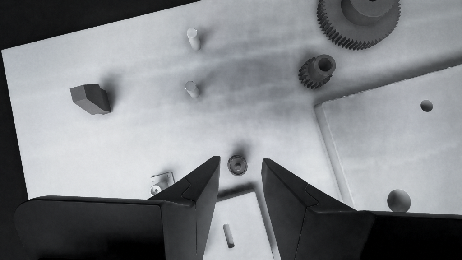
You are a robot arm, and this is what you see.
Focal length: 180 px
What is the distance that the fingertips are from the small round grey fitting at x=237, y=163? Right now, the small round grey fitting at x=237, y=163 is 2.0 centimetres from the gripper tips.
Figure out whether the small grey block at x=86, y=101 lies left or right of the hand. In this image, the small grey block at x=86, y=101 sits on the gripper's left.
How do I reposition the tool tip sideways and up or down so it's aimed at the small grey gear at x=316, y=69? The planar move that aligns the end effector with the small grey gear at x=316, y=69 is 5.4 centimetres right and 5.4 centimetres up.
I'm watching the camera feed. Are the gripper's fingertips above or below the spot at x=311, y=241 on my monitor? In the image, the gripper's fingertips are above the spot at x=311, y=241.
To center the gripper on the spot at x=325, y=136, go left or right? In this image, the spot at x=325, y=136 sits on the gripper's right.
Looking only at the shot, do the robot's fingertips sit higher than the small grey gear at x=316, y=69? No.
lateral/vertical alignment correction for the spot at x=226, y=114 The sideways and vertical offset from the gripper's axis to the spot at x=226, y=114 is 1.0 centimetres left and 2.0 centimetres up.
